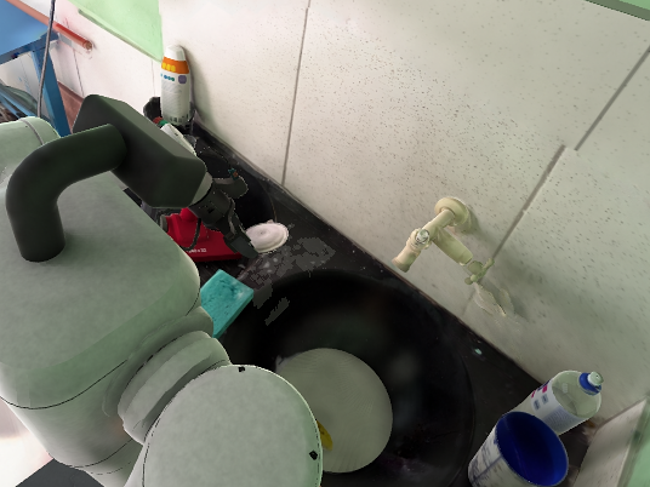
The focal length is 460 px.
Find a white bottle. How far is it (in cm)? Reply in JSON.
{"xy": [177, 78], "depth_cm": 121.4}
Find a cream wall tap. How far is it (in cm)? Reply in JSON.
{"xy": [432, 231], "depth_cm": 75.2}
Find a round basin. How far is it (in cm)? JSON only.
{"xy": [446, 441], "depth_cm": 84.2}
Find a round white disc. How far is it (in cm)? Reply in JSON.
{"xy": [268, 234], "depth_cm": 93.9}
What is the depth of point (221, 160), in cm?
127.1
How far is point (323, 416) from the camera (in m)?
0.96
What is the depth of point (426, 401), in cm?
93.7
